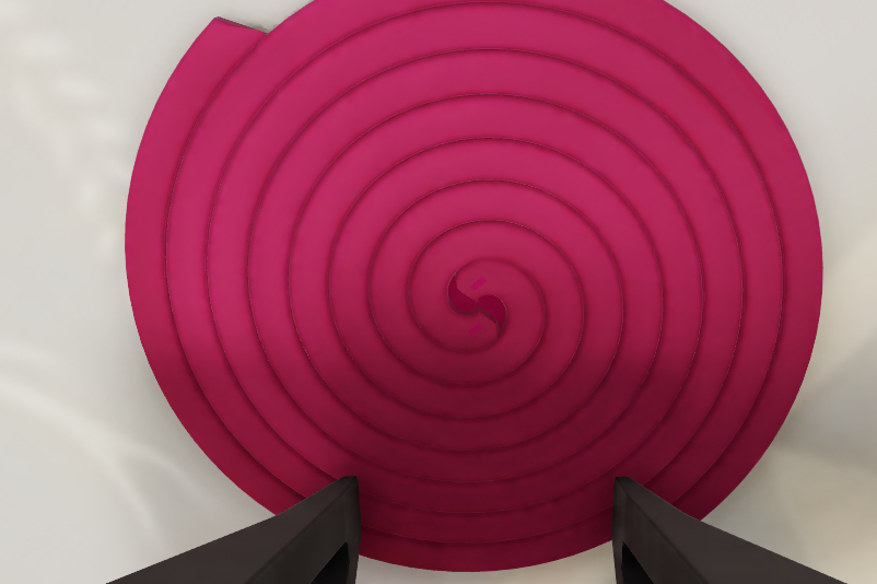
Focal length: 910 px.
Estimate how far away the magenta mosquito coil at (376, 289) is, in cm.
16.5
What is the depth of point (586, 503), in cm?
18.4
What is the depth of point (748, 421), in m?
0.178
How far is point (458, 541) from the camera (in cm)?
18.8
